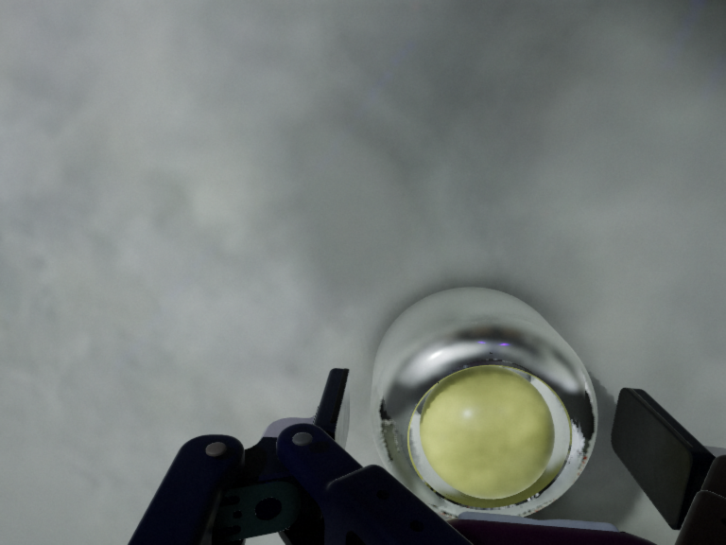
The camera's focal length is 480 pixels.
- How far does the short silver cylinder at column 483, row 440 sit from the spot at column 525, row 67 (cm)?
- 12.6 cm
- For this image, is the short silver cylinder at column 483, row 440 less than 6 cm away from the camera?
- no
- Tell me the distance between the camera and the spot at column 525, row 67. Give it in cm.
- 16.8 cm
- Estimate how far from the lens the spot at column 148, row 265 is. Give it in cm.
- 19.3 cm
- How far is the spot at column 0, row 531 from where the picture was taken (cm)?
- 22.8 cm
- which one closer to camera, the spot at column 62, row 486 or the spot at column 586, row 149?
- the spot at column 586, row 149
